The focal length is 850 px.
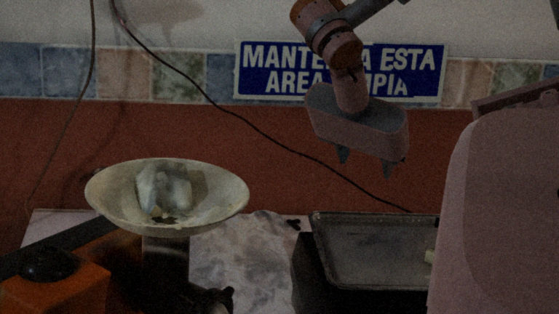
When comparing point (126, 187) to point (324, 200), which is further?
point (324, 200)

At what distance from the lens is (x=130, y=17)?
1534 mm

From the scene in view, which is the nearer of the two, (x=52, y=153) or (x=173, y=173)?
(x=173, y=173)

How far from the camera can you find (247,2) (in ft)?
5.067

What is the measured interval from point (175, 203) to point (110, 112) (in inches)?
21.46

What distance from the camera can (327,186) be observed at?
67.52 inches

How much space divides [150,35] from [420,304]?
68.2 centimetres

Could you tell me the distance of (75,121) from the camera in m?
1.605

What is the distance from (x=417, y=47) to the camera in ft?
5.274

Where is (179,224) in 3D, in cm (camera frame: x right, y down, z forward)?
(-12.6, 8.5, 107.2)

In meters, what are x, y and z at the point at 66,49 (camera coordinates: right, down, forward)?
(-0.385, -0.194, 1.543)

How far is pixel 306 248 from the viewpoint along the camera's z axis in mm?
1432

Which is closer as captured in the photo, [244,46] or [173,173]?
[173,173]

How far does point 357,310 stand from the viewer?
4.146 feet

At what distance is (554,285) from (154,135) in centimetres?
129.3

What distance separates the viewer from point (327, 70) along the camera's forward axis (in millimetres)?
1608

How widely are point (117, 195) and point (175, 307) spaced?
0.163 meters

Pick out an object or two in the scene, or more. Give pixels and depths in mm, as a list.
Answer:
- cream round bowl (213,184): 1144 mm
